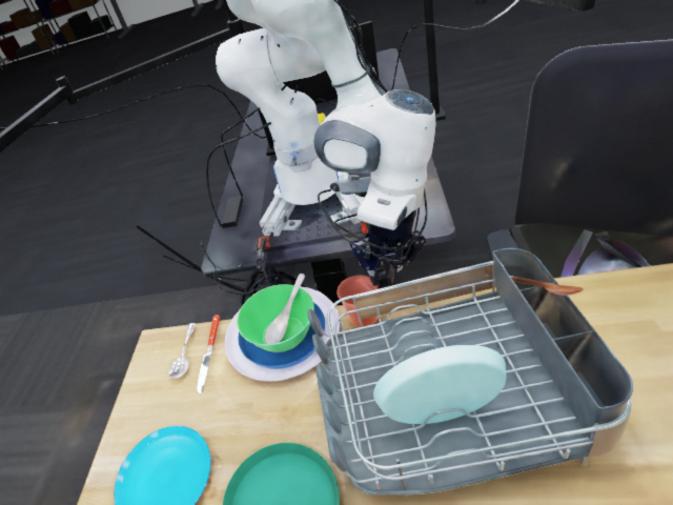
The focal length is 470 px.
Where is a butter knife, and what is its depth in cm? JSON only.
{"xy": [212, 328], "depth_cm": 104.9}
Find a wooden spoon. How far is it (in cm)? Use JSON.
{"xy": [553, 287], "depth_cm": 67.3}
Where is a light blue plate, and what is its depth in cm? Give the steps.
Location: (424, 380)
Endpoints: (374, 398), (505, 369)
Span in pixels = sqrt((505 - 374)^2 + (398 - 369)^2) = 134 px
Physical span ≈ 17.6 cm
Distance = focal length * physical span / span in pixels = 470 * 17.6 / 134 = 61.7 cm
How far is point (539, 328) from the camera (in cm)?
67.8
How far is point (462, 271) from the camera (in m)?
0.836
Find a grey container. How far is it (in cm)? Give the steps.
Location: (576, 352)
Endpoints: (510, 248), (616, 418)
Span in pixels = sqrt((616 - 510)^2 + (418 - 248)^2) = 200 px
Physical span ≈ 30.3 cm
Distance = focal length * physical span / span in pixels = 470 * 30.3 / 200 = 71.2 cm
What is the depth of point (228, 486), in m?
0.758
